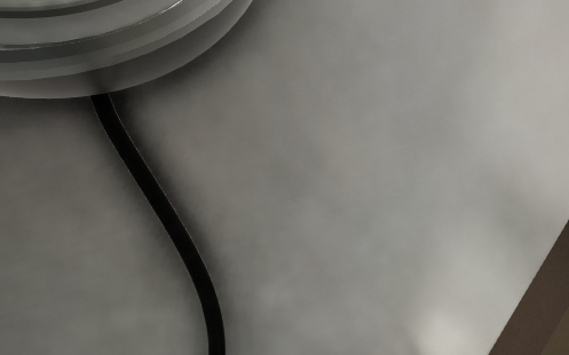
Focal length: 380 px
Operator: Is it more than 0.07 meters from the camera to the spot at (292, 190)? True or false?
Robot: true
Operator: If I drew a straight line from the black power cord near (210, 296) to the spot at (329, 313), how long would it be? Measure in m.
Robot: The actual distance between the black power cord near (210, 296) and the spot at (329, 313) is close to 0.055 meters.
Operator: Depth estimate for the black power cord near (210, 296), please. Measure in m.
Robot: In this image, the depth of the black power cord near (210, 296) is roughly 0.136 meters.
Operator: In terms of distance to the camera, which is greater: the spot at (156, 68) or the spot at (474, 117)?
Robot: Ranking the spot at (156, 68) and the spot at (474, 117) by depth, the farther comes out as the spot at (474, 117).
Operator: Find the depth of the spot at (329, 313). Measure in m.
Robot: Along the camera's viewing axis, the spot at (329, 313) is 0.163 meters out.
Operator: Guess how far the spot at (524, 190) is from the lens. Measure in m.
Robot: The z-distance from the camera to the spot at (524, 190) is 0.183 meters.
